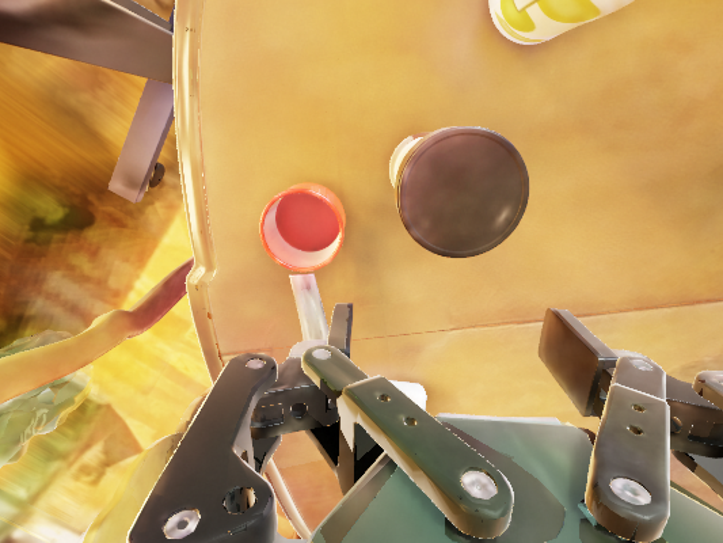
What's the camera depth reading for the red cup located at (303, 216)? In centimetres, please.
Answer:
It's roughly 26.9 cm from the lens.
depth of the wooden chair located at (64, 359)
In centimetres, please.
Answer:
Depth: 32.6 cm.
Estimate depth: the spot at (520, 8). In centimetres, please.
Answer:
About 19.5 cm.
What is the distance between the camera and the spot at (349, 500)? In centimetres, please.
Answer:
Around 7.3 cm.
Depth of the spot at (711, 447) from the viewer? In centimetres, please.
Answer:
Looks like 10.9 cm.
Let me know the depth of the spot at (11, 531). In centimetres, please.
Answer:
I'd say 132.1 cm.
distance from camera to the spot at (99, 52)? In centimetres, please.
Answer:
That's 55.6 cm.
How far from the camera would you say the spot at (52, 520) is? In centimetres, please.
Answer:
I'd estimate 140.4 cm.
